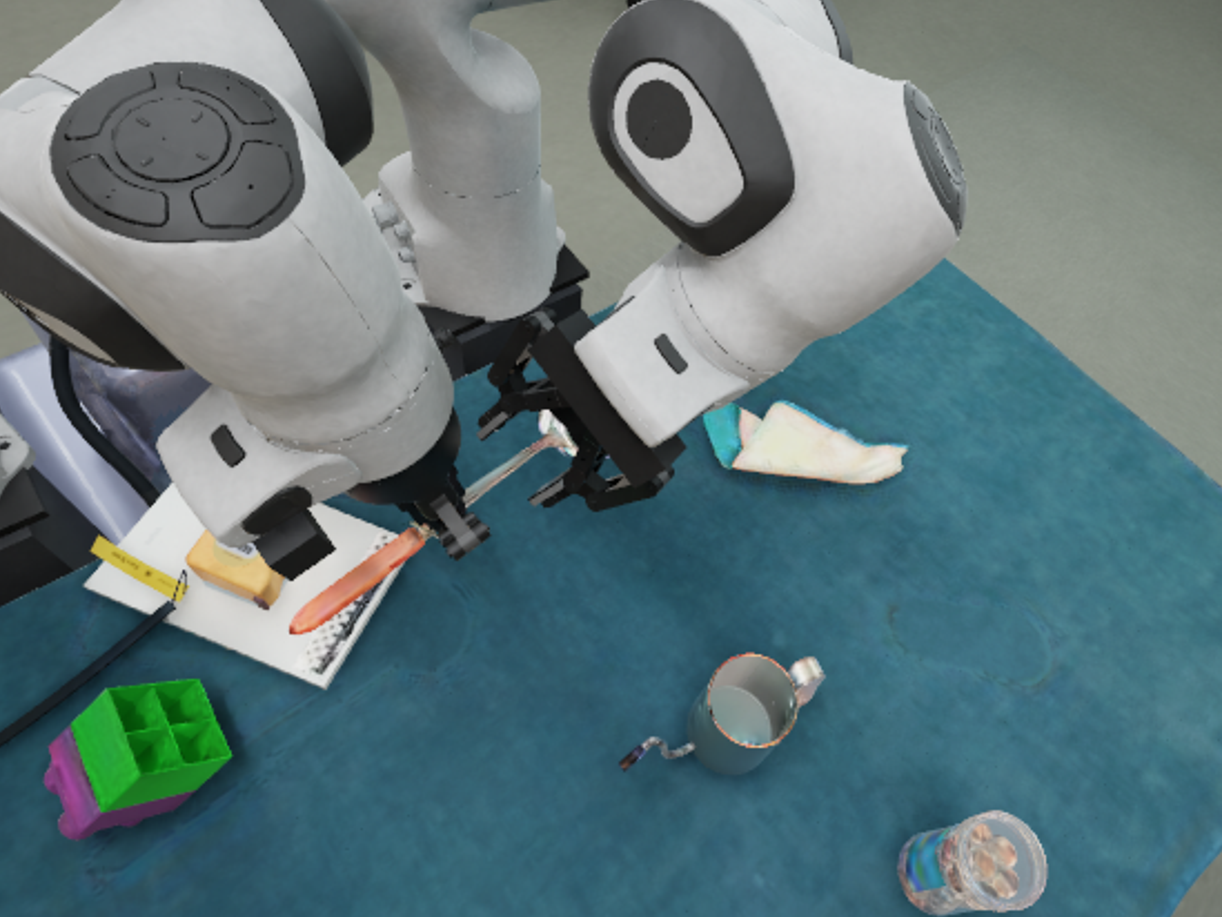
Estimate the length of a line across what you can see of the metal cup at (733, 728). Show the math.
Real size ≈ 6.4 cm
Opposite edges: (700, 694), (763, 760)
Apparent size = √((763 − 700)² + (760 − 694)²) = 91 px
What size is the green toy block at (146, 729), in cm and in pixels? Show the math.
Real size ≈ 7.3 cm
Opposite edges: (131, 685), (170, 796)
Apparent size = √((170 − 131)² + (796 − 685)²) = 118 px
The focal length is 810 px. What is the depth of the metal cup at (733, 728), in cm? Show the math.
Depth = focal length × real size ÷ apparent size = 810 × 6.4 ÷ 91 = 57.0 cm
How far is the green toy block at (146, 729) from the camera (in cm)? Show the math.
Depth = focal length × real size ÷ apparent size = 810 × 7.3 ÷ 118 = 50.1 cm
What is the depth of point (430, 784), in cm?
56.4
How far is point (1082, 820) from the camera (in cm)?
62.7
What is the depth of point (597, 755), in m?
0.59
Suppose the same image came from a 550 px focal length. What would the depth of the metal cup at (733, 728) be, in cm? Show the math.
Depth = focal length × real size ÷ apparent size = 550 × 6.4 ÷ 91 = 38.7 cm
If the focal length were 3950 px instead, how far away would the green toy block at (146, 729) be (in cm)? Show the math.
Depth = focal length × real size ÷ apparent size = 3950 × 7.3 ÷ 118 = 244.4 cm
